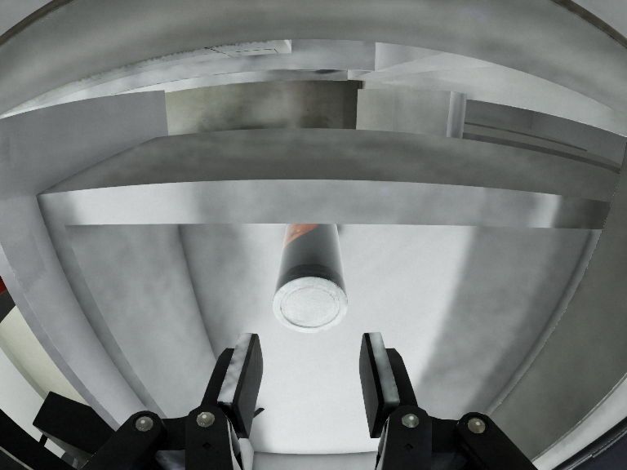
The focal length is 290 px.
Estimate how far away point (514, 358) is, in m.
0.337
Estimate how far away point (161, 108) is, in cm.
21.2
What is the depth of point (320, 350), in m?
0.305
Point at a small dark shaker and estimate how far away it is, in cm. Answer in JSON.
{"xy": [327, 250], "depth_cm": 17.2}
